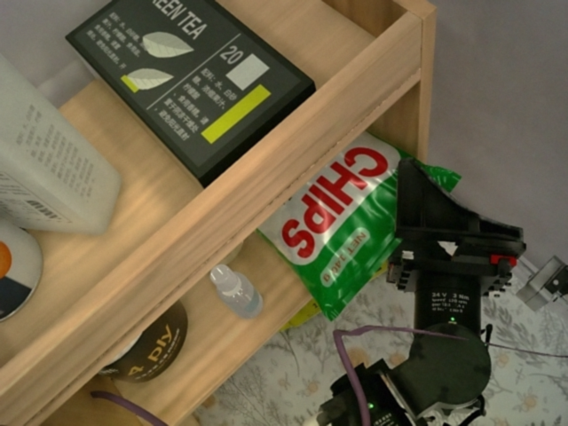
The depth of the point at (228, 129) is 368 mm.
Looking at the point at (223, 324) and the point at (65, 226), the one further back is the point at (223, 324).
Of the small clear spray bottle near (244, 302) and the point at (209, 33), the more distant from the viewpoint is the small clear spray bottle near (244, 302).
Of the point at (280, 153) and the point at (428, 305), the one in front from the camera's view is the point at (280, 153).
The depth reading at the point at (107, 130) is 452 mm.
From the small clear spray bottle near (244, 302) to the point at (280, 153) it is 220 mm.
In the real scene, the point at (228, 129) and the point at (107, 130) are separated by 135 mm, point to point.
